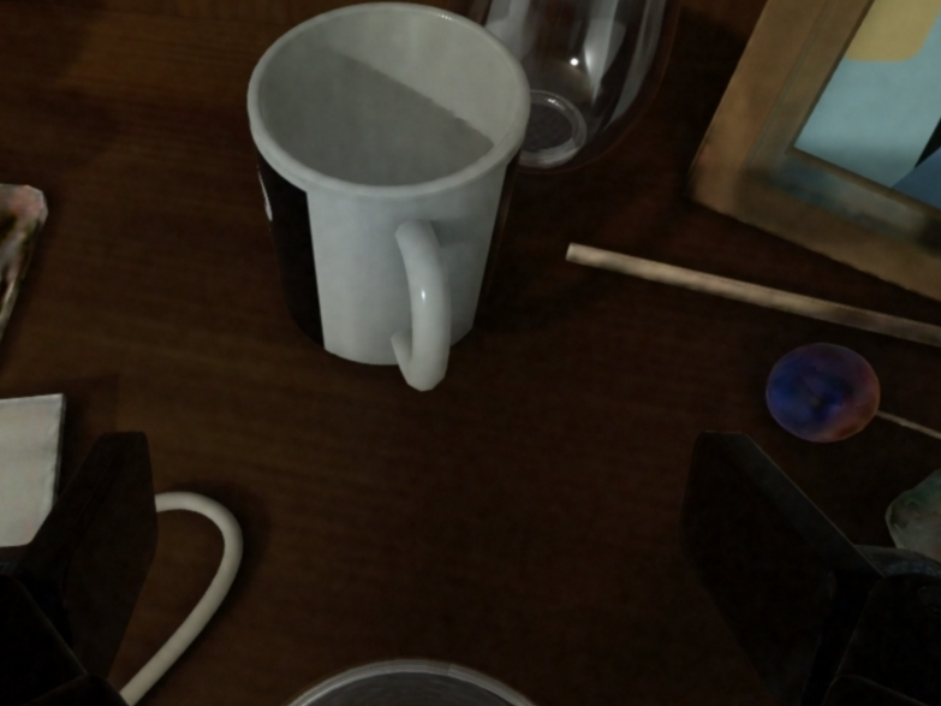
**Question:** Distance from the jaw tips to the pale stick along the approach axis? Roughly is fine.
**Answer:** 6 in

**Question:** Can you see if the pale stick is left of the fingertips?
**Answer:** no

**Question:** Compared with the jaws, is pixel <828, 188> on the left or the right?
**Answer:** right

